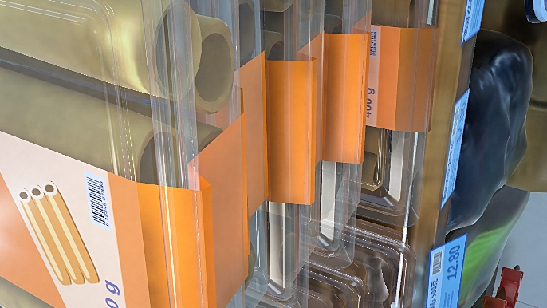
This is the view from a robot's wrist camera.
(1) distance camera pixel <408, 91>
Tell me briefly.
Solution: Somewhere near 382 millimetres.
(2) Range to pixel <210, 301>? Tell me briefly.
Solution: The camera is 192 millimetres from pixel <210, 301>.
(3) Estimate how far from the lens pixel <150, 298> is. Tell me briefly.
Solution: Around 197 millimetres.
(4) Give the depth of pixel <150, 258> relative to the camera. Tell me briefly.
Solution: About 189 millimetres from the camera.
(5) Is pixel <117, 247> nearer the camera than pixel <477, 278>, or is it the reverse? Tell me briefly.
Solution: Pretty sure it's pixel <117, 247>.
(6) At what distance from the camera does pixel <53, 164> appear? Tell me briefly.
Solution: Close to 198 millimetres.
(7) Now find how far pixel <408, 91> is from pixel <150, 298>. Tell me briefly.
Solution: approx 234 millimetres
